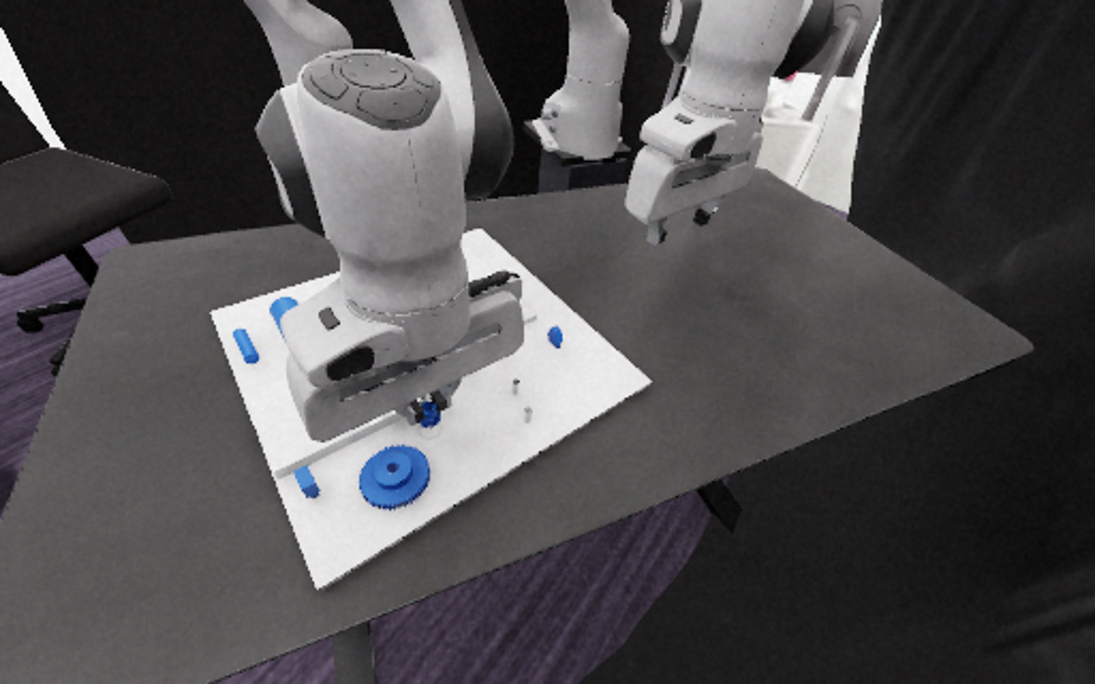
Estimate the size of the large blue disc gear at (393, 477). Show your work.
Physical size: about 6.3 cm
Endpoints: (359, 477), (429, 477)
Apparent size = 429 - 359 = 70 px
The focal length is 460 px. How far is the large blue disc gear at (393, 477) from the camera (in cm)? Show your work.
Depth = focal length * physical size / apparent size = 460 * 6.3 / 70 = 41.4 cm
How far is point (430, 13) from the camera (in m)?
0.324
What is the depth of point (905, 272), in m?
0.768
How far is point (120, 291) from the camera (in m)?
0.581
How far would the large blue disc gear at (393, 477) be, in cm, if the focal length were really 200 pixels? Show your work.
Depth = focal length * physical size / apparent size = 200 * 6.3 / 70 = 18.0 cm
